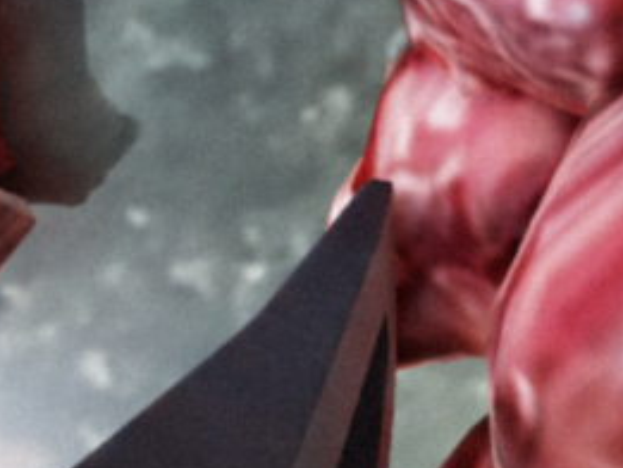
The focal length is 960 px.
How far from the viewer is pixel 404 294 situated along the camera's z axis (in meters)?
0.11

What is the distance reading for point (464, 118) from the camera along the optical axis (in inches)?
3.87

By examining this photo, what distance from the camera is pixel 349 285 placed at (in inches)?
3.16

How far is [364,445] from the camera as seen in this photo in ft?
0.32

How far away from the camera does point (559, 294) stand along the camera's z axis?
61 millimetres

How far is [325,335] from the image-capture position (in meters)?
0.07

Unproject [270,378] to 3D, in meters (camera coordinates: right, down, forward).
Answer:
(-0.002, 0.010, 0.068)

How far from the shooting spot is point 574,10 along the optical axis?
0.08 meters

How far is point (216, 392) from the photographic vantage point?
0.219 ft

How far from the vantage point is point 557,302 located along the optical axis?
61 millimetres
